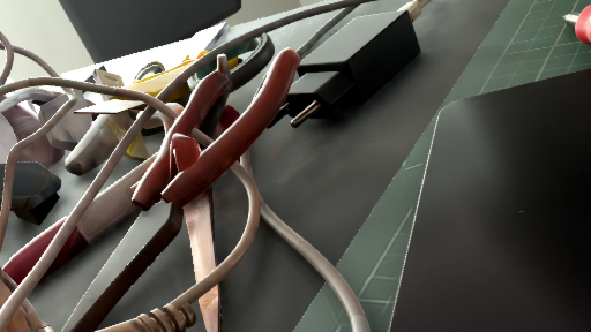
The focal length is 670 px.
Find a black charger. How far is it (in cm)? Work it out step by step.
Location: (350, 51)
Edges: (289, 116), (410, 19)
Size in the image = √((410 - 289)² + (116 - 19)²) = 155 px
True size ≈ 7.4 cm
Depth = focal length × true size / size in the image = 670 × 7.4 / 155 = 32.0 cm
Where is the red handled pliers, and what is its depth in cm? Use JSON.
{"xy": [151, 233], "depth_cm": 24.4}
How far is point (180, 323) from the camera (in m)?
0.200
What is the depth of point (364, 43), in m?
0.302
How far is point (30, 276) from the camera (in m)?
0.237
